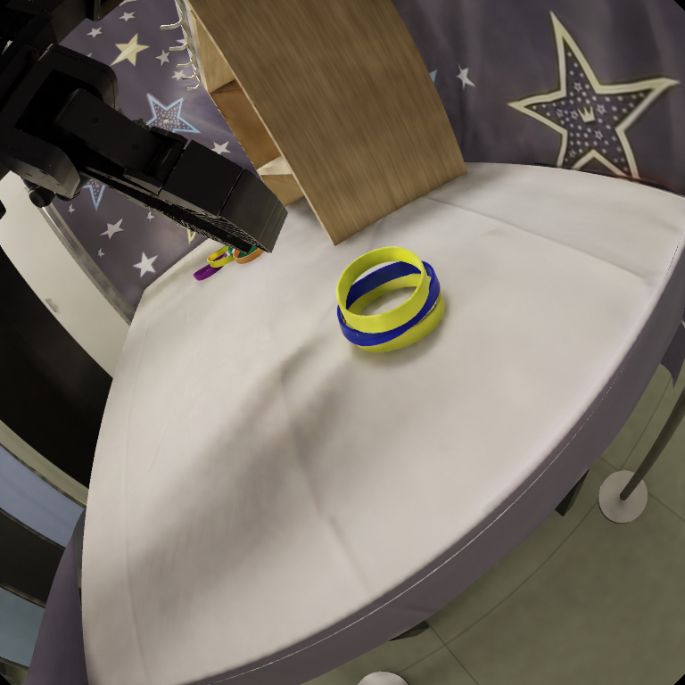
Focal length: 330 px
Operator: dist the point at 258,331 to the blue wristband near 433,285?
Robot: About 17.0 cm.
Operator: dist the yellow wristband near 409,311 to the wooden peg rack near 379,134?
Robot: About 24.8 cm.
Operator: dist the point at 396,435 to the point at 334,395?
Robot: About 5.1 cm.
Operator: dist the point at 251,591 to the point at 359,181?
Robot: About 36.4 cm.
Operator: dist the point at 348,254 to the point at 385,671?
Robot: About 89.0 cm.
